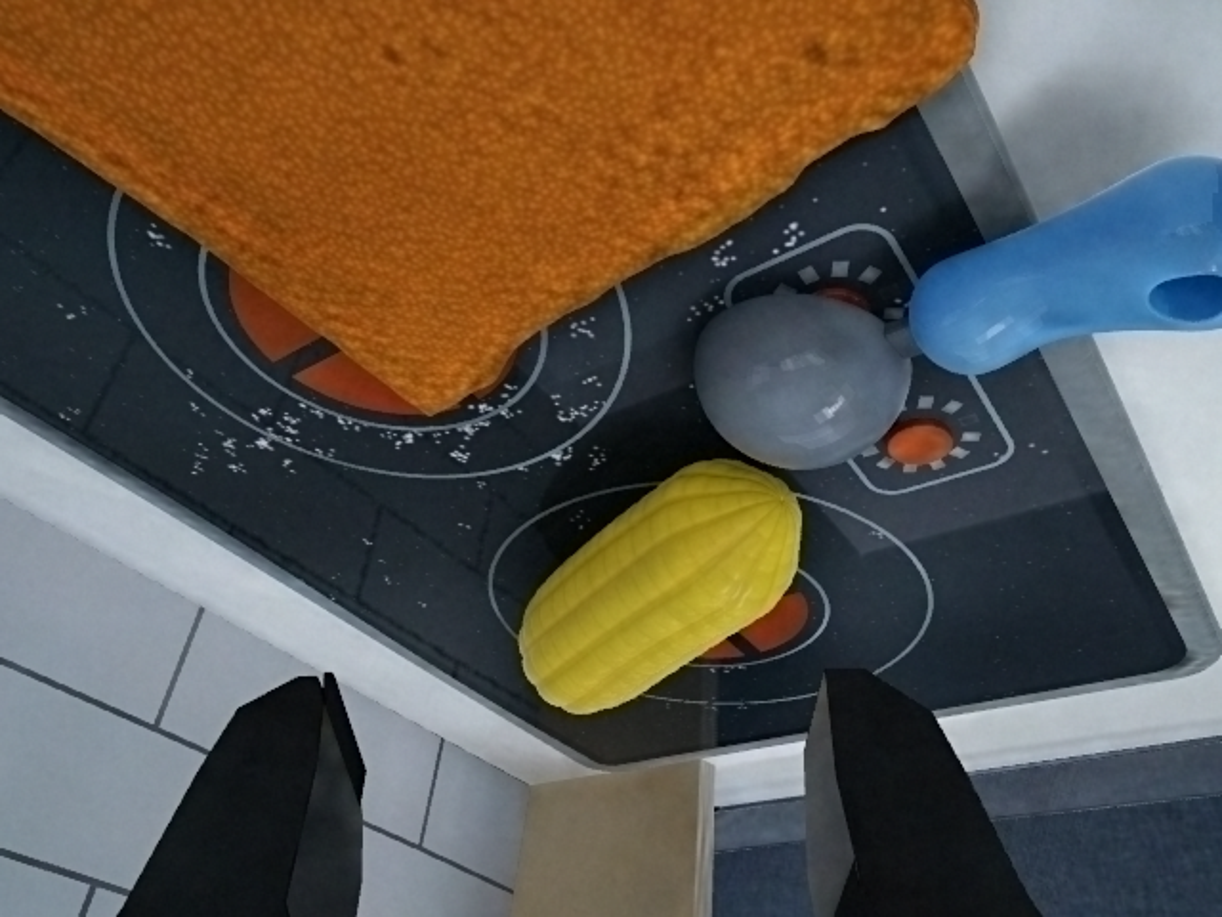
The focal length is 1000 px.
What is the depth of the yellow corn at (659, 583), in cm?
19.4
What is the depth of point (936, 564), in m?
0.219
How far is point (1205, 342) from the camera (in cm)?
16.7
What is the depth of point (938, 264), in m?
0.147
